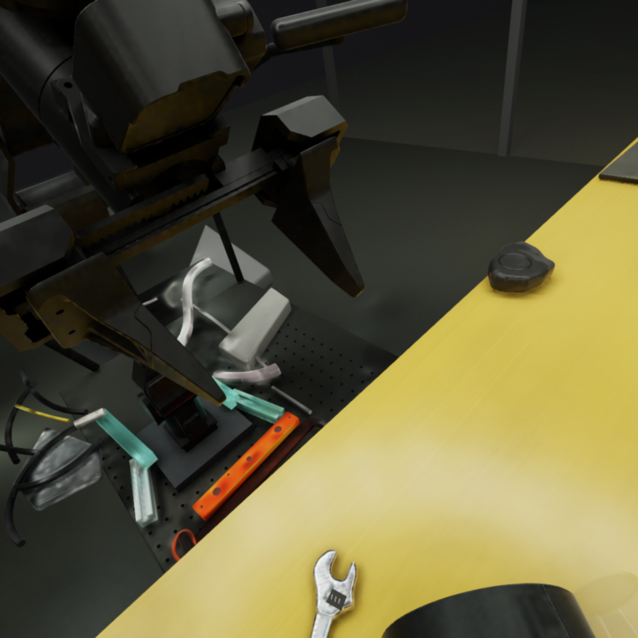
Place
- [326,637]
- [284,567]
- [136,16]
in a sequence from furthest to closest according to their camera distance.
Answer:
[284,567] > [326,637] > [136,16]

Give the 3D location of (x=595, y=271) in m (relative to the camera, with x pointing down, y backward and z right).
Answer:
(-0.071, -0.620, 0.410)

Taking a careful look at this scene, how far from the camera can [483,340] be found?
1.806 ft

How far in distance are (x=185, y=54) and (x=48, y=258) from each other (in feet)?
0.271

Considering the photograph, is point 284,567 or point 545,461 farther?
point 545,461

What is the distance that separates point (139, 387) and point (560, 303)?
582 millimetres

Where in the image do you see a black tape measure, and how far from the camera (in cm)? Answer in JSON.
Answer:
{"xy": [516, 263], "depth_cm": 61.6}

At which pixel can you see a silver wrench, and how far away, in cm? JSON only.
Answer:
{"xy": [329, 606], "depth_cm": 33.6}

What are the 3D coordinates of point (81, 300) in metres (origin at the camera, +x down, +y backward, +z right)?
(-0.007, -0.152, -0.087)

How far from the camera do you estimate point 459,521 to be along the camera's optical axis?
38.1 cm

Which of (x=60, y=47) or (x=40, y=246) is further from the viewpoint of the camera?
(x=60, y=47)

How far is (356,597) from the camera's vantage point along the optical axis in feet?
1.143

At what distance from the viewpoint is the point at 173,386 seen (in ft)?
1.803

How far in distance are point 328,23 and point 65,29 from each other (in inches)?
16.37

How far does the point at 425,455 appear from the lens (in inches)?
17.20

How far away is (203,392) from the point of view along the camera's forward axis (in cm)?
17.4

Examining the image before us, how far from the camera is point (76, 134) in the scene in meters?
0.183

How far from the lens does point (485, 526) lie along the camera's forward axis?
374 millimetres

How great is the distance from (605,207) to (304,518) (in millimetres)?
748
